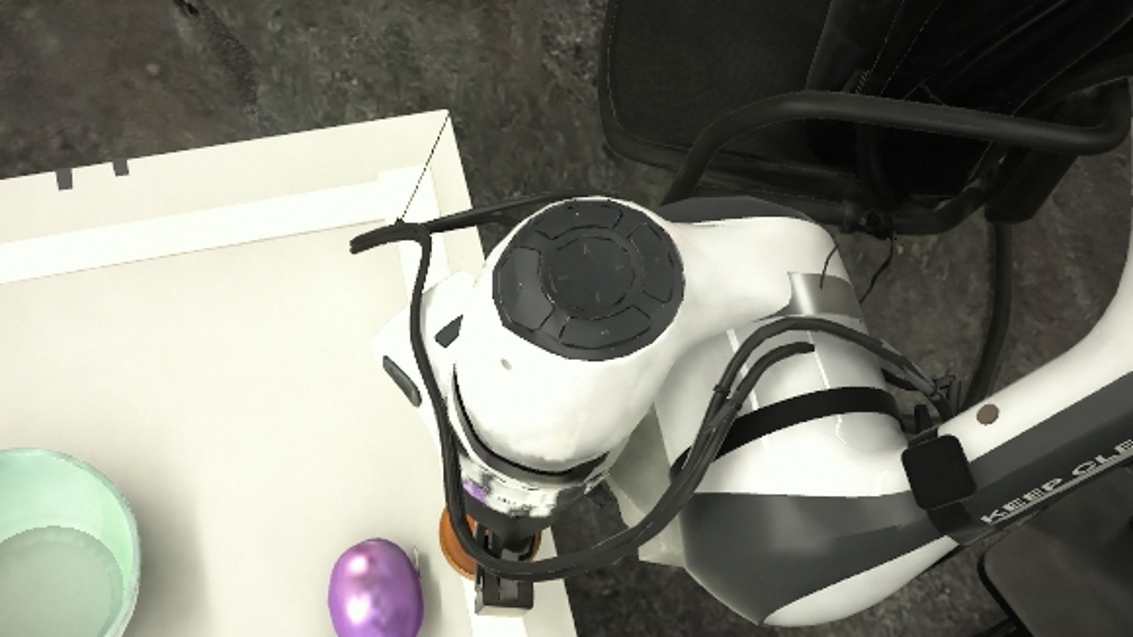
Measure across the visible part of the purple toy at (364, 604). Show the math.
Physical size ≈ 6.1 cm
Edges: (328, 604), (423, 604)
Size in the image = 423 − 328 = 95 px
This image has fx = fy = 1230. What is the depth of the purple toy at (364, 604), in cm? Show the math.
Depth = focal length × physical size ÷ size in the image = 1230 × 6.1 ÷ 95 = 79.0 cm
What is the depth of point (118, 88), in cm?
195.2
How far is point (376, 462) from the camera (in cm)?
86.5
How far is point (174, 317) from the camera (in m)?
0.910
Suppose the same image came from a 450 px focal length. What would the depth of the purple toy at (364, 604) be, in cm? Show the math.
Depth = focal length × physical size ÷ size in the image = 450 × 6.1 ÷ 95 = 28.9 cm
